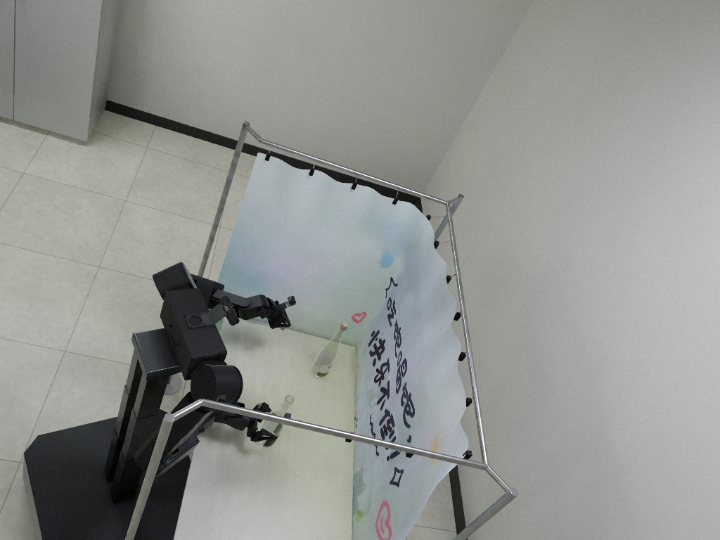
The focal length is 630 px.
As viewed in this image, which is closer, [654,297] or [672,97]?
[654,297]

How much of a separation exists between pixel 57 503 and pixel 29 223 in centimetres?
179.4

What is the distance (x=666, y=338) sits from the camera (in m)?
2.253

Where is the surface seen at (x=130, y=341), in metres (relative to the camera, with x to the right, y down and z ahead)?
(-1.198, 0.372, 3.302)

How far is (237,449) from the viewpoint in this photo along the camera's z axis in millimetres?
2293

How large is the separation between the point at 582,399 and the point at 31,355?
2537 mm

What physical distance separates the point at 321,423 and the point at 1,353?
163.6cm

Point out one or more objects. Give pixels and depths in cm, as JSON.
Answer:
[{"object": "clear glass wine bottle", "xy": [324, 354], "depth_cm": 255.0}]

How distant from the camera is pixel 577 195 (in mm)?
3010

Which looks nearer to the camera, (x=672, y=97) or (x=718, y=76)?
(x=718, y=76)

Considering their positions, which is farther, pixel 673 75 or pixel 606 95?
pixel 606 95

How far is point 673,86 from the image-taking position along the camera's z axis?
8.397ft

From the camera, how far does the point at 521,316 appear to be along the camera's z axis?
3210 mm

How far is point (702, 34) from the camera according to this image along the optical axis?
2.480m

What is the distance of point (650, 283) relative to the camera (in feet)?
7.866

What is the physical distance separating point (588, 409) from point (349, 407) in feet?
3.169

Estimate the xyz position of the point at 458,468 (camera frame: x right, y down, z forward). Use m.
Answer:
(0.531, 1.075, 3.425)

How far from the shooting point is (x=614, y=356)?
8.154 ft
